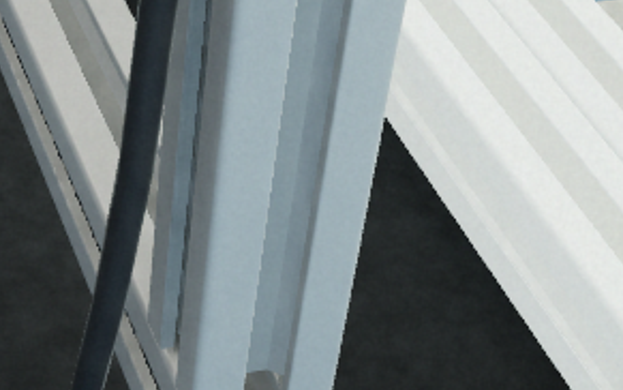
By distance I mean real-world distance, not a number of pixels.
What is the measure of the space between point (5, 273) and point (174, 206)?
8.6cm

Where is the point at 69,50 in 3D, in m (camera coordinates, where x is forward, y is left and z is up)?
(0.248, 0.038, 0.023)

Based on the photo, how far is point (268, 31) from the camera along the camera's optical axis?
0.157 meters

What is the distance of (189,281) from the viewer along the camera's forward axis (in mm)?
182

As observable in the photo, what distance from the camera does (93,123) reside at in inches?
9.21

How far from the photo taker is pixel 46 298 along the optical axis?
25.8 cm

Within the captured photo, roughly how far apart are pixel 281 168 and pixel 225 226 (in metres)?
0.011

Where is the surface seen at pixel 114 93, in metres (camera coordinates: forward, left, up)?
(0.250, 0.031, 0.016)

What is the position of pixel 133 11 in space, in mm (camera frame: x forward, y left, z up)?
(328, 37, 38)

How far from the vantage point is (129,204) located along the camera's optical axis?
17.1 centimetres

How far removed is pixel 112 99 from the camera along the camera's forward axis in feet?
0.817

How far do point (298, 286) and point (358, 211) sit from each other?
13 millimetres

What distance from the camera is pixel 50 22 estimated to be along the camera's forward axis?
0.253 m

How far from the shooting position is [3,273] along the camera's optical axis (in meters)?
0.262

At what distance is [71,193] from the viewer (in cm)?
24.0
